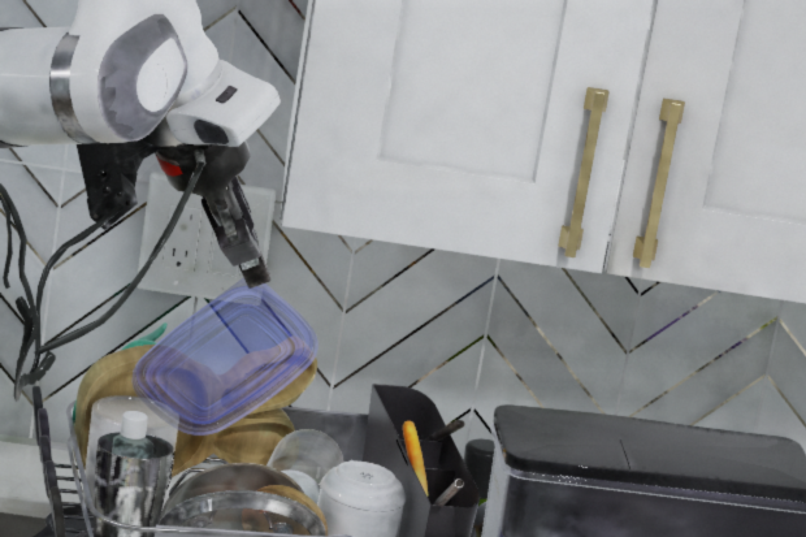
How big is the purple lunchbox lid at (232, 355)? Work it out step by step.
Actual span ≈ 16.3 cm
Opposite edges: (155, 413), (294, 309)
Apparent span = √((294 - 155)² + (413 - 309)²) = 174 px
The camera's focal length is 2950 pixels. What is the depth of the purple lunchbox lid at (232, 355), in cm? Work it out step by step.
Depth = focal length · actual span / apparent span = 2950 · 16.3 / 174 = 276.4 cm
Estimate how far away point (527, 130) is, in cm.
263.8
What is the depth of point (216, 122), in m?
2.441
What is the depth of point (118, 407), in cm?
276.8
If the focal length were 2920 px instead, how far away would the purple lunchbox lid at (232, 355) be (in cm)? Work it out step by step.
Depth = focal length · actual span / apparent span = 2920 · 16.3 / 174 = 273.5 cm
